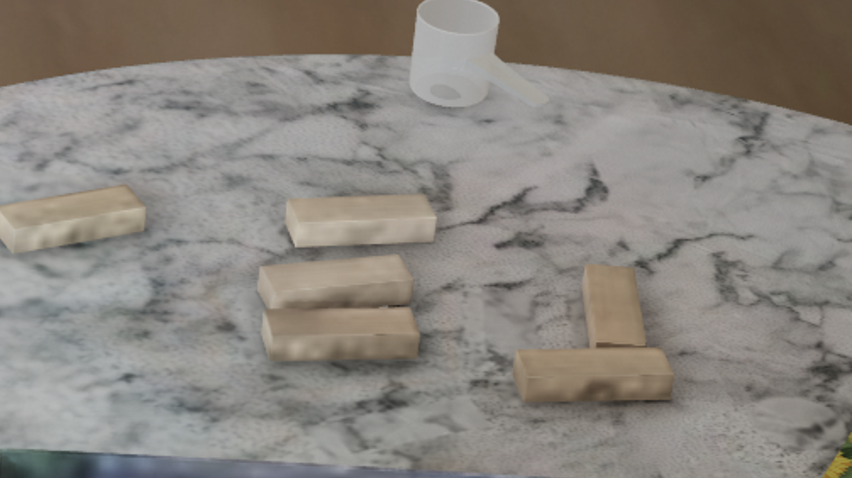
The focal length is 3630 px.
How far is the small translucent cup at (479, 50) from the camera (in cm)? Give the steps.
Actual size: about 5.7 cm
Endpoints: (479, 2), (479, 101)
Size in the image = 101 - 2 = 99 px
Distance = focal length * actual size / size in the image = 3630 * 5.7 / 99 = 209.0 cm
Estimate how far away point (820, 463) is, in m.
1.753
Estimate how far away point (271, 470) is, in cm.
150.7
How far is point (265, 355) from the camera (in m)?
1.797
